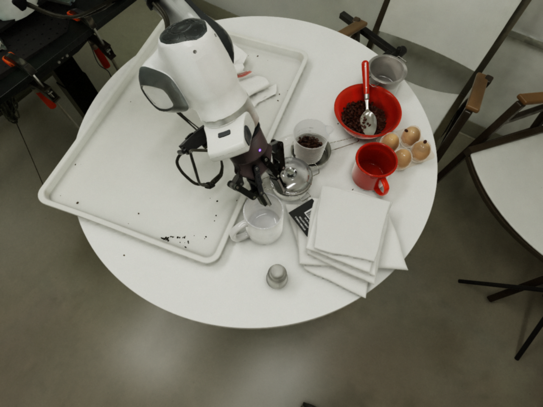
Q: When you look at this photo, can you tell me which of the two, the grey metal container at <383, 73> or the white mug at <256, 217>, is positioned farther away from the camera that took it?
A: The grey metal container sits farther back.
Q: When you look at this photo, can you tell me which of the two, the red bowl at <394, 112> or the point at <186, 353>, is positioned farther away from the camera that took it?
A: The point at <186, 353> sits farther back.
Q: When you look at this photo, can you tell me which of the two, the folded white cloths at <366, 216> or the red mug at <371, 161>, is positioned farther away from the camera that took it?
A: The red mug sits farther back.
Q: When you look at this photo, can you tell me which of the two, the chair at <519, 178> or the point at <459, 229>, is positioned farther away from the camera that took it?
A: The point at <459, 229> sits farther back.
Q: When you look at this photo, can you tell me which of the two, the point at <250, 155> or the point at <26, 225>, is positioned farther away from the camera that took it?
A: The point at <26, 225> sits farther back.
Q: When you look at this photo, can you tell me which of the two, the point at <224, 348> or the point at <311, 283>, is positioned farther away from the camera that took it?
A: The point at <224, 348> sits farther back.
Q: So how far is the grey metal container at <383, 73> from the chair at <519, 178>?
A: Just about 67.3 centimeters.
